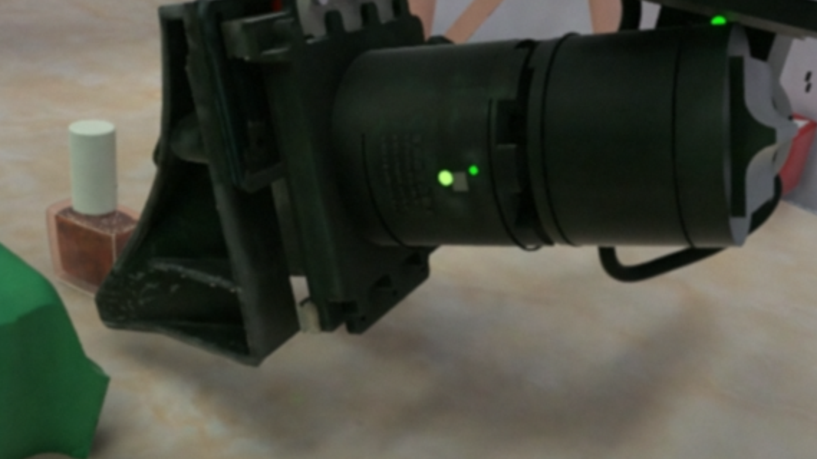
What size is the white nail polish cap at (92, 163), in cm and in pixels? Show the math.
Real size ~ 3.4 cm
Edge pixels: (91, 120), (95, 214)
Size in the image = sqrt((95 - 91)**2 + (214 - 120)**2) = 94 px
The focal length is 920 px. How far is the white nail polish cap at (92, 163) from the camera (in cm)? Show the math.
Depth = focal length * real size / size in the image = 920 * 3.4 / 94 = 33.3 cm
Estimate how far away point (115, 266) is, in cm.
29.4
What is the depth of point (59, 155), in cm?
44.6
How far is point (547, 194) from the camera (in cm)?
22.8
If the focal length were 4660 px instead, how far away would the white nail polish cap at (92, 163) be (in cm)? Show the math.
Depth = focal length * real size / size in the image = 4660 * 3.4 / 94 = 168.6 cm
